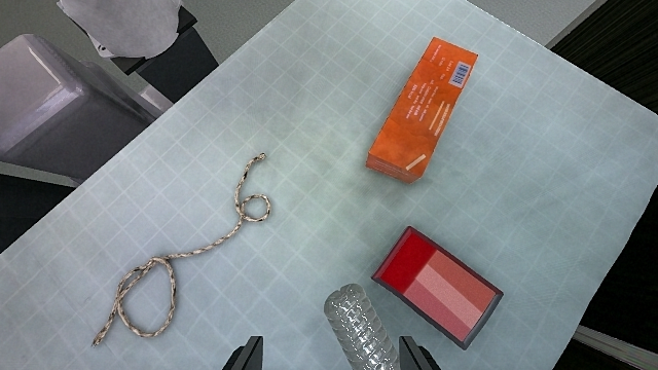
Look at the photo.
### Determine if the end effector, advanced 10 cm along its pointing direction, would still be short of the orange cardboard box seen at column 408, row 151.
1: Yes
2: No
1

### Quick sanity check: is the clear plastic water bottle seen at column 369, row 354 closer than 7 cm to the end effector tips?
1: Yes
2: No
2

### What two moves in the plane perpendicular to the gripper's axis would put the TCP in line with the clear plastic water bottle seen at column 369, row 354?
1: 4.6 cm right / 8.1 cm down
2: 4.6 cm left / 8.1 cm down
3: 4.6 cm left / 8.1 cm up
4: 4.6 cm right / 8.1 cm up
1

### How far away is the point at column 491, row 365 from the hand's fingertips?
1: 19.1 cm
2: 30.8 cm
2

